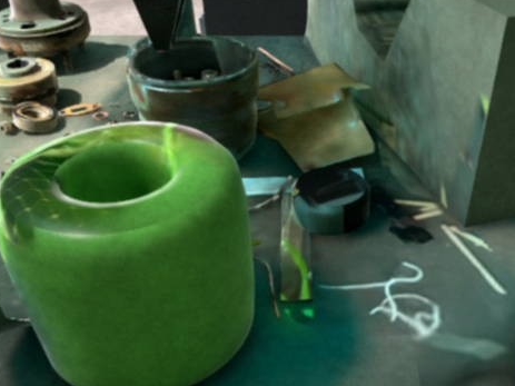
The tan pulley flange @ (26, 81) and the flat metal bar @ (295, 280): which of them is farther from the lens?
The tan pulley flange
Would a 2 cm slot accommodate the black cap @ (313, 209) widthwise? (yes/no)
No
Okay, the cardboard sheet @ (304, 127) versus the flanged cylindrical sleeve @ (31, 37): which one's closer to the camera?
The cardboard sheet
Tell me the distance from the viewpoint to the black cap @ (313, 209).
39.4 cm
